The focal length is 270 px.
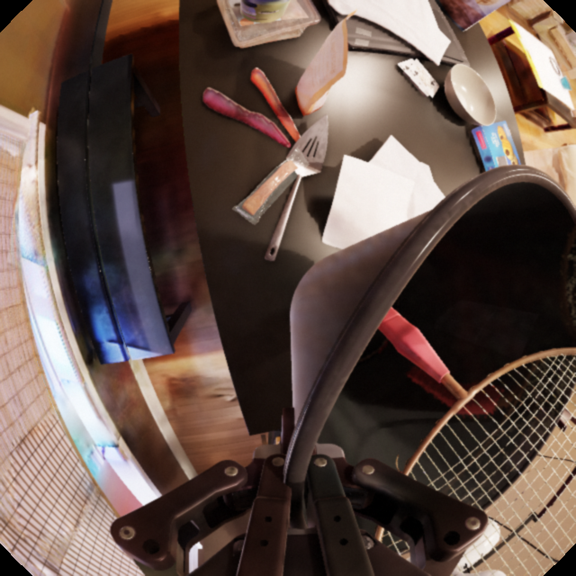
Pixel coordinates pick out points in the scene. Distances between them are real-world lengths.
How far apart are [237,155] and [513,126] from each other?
0.833 m

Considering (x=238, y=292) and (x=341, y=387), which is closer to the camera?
(x=341, y=387)

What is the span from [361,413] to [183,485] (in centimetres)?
25.4

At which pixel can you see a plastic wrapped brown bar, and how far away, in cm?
(293,168), 40.9 cm

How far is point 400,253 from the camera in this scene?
2.80 inches

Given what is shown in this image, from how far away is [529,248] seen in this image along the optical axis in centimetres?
15.0

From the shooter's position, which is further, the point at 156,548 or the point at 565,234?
the point at 565,234

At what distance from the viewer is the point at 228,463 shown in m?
0.088

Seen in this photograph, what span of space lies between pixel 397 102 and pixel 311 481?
2.030 feet

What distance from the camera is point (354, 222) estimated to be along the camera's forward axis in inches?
16.56

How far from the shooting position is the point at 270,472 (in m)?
0.083

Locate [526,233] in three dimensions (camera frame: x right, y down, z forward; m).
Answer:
(0.180, -0.041, 0.140)

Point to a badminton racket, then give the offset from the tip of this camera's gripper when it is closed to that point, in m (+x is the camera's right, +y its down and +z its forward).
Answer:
[414, 342], offset (0.103, -0.028, 0.071)

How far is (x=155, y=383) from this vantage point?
122.6cm

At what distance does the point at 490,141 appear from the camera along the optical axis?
444 mm

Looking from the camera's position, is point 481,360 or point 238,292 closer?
point 481,360

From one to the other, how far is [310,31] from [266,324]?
24.09 inches

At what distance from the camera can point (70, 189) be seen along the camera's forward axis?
586mm

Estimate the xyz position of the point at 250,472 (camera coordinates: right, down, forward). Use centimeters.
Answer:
(-1.5, 7.4, 8.8)
